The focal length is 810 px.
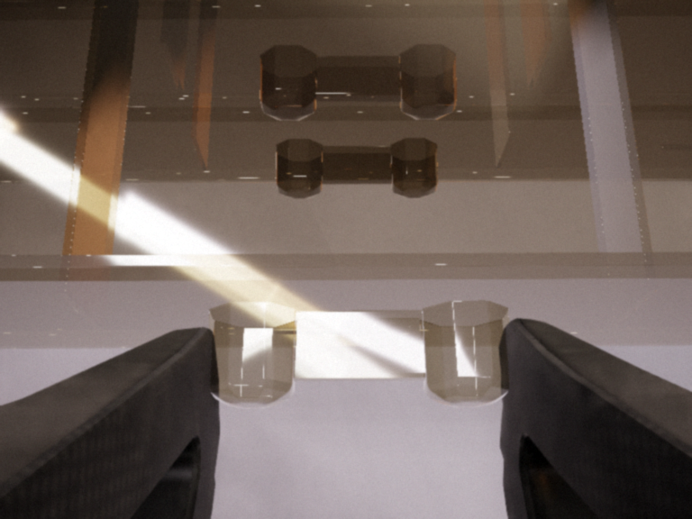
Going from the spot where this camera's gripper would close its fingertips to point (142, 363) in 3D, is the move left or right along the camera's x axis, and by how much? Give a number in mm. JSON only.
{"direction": "left", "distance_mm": 21}

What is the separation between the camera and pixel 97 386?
0.067 metres

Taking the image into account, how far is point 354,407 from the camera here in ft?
0.591

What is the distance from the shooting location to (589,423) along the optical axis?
64 millimetres

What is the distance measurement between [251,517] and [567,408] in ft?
0.385

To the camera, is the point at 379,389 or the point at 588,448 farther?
the point at 379,389

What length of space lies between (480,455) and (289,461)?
4.2 cm

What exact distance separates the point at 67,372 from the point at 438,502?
8.7 centimetres

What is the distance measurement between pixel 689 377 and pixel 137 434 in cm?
15.2

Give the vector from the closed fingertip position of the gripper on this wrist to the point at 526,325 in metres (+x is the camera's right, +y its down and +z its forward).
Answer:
(0.019, -0.006, -0.007)

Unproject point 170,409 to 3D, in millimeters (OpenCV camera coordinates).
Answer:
(-16, 14, 74)

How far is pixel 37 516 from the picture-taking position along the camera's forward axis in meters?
0.045

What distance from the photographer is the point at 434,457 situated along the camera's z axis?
6.94 inches

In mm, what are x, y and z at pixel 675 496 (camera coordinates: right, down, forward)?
(20, 14, 49)

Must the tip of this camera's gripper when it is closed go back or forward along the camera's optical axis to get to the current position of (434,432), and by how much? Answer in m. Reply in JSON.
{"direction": "forward", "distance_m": 0.079}

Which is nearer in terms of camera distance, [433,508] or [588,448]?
[588,448]

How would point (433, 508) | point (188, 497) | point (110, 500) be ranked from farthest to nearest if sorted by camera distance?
point (433, 508), point (188, 497), point (110, 500)

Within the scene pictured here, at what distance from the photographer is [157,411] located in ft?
0.227

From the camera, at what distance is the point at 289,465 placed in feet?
0.576

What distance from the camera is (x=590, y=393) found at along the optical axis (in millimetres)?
64

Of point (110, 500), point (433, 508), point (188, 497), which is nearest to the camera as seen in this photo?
point (110, 500)

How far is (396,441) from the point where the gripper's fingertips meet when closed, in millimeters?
83

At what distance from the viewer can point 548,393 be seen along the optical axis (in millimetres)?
75

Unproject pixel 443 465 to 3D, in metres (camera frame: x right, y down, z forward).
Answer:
(0.021, 0.045, 0.176)

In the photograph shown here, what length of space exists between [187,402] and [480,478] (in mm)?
110
